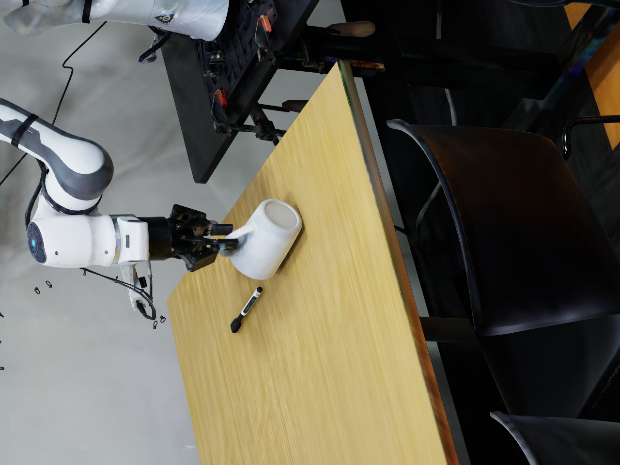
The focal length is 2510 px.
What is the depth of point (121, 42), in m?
5.34
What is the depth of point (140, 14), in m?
4.56
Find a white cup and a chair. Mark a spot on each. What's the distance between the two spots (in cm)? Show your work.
White cup: pixel (270, 230), depth: about 426.6 cm
Chair: pixel (551, 346), depth: about 423.2 cm
Gap in the image plane: about 51.3 cm
Depth gap = 426.6 - 423.2 = 3.4 cm
Distance = sqrt(gap in the image plane^2 + depth gap^2) = sqrt(51.3^2 + 3.4^2) = 51.4 cm
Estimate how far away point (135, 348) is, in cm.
488.0
